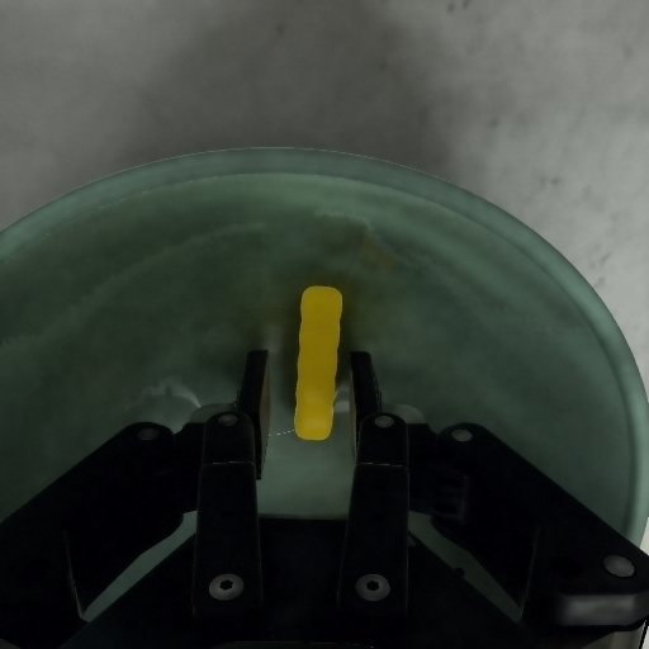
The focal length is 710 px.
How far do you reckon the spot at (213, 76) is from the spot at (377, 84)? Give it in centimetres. 4.6
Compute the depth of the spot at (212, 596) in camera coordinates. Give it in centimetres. 11.9
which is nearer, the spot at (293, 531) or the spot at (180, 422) spot at (293, 531)
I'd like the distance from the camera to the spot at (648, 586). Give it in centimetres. 12.7
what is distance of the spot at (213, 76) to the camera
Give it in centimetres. 19.5
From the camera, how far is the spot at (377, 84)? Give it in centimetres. 20.1
